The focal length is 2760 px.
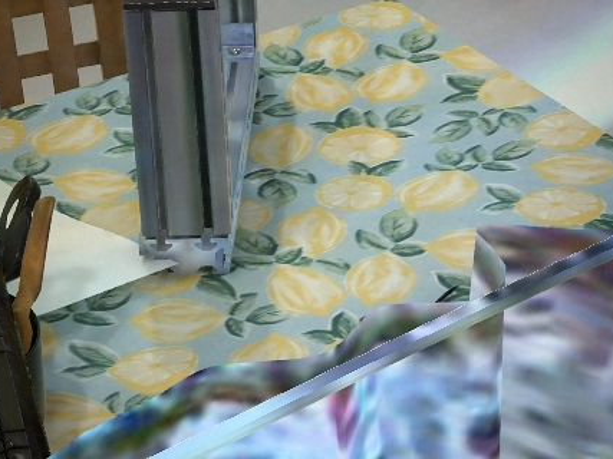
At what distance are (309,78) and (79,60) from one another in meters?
0.255

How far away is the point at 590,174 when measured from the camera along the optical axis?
101.85 inches

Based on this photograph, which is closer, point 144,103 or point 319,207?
point 144,103

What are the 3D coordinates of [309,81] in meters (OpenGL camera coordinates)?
(0.003, 0.151, -2.793)

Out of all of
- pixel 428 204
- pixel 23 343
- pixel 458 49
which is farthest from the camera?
pixel 458 49

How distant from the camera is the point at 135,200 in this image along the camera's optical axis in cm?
258.9

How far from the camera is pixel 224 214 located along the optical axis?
242.6cm

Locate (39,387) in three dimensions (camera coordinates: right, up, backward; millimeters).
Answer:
(-215, -128, -2218)

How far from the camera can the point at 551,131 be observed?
266.8cm

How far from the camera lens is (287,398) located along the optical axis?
82.8 cm

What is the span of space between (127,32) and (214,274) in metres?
0.247

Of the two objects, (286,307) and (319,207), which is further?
(319,207)

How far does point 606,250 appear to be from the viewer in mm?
875

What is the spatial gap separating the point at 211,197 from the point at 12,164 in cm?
32.2

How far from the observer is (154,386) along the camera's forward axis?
7.544ft

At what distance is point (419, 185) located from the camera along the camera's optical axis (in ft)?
8.480

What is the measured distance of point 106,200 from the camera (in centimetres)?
259.2

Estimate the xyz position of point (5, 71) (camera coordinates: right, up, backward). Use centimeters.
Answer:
(-31.3, 16.5, -286.3)

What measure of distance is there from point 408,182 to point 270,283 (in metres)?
0.218

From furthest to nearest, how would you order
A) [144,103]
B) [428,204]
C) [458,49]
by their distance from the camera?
1. [458,49]
2. [428,204]
3. [144,103]

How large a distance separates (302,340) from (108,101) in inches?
20.46

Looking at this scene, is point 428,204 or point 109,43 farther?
point 109,43

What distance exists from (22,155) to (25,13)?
0.232 meters
